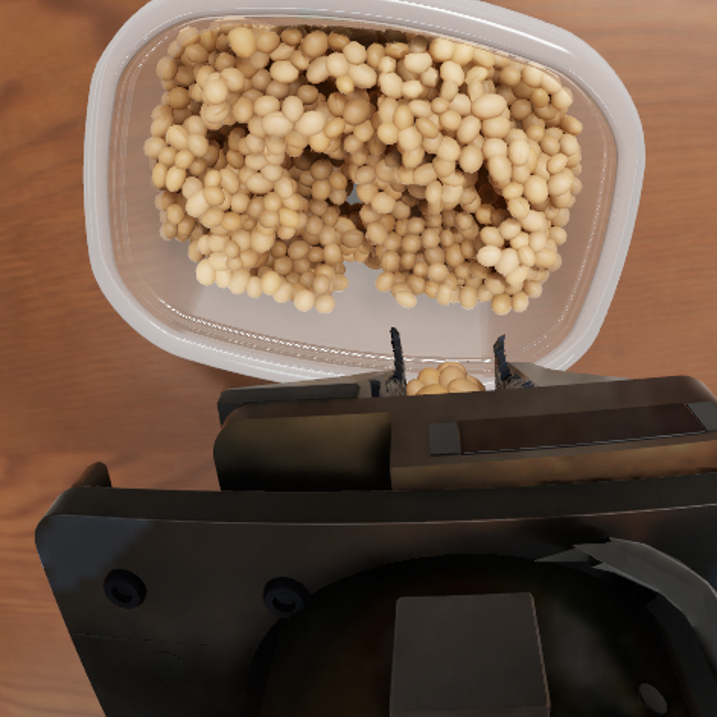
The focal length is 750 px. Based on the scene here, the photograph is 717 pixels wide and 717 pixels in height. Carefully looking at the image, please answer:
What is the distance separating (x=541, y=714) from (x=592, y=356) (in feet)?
0.896

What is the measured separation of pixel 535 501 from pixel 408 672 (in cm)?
2.9

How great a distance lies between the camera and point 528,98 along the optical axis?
21.2 centimetres

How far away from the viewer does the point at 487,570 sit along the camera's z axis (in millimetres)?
75

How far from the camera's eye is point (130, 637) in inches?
3.49

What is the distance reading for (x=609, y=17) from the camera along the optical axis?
0.775 ft

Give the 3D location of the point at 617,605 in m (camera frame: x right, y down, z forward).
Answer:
(0.027, 0.027, 0.075)

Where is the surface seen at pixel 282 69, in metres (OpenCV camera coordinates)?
(-0.023, -0.084, 0.206)

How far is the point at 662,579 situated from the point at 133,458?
328 mm

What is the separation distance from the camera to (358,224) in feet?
0.871

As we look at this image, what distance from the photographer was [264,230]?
9.47 inches

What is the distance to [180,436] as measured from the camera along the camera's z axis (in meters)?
0.346

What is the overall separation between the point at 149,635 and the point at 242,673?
13 mm

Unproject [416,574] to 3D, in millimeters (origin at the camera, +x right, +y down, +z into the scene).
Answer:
(6, 23, 76)

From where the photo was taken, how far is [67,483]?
37.0cm

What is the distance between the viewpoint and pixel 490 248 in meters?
0.228

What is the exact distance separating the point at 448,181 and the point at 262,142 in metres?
0.058
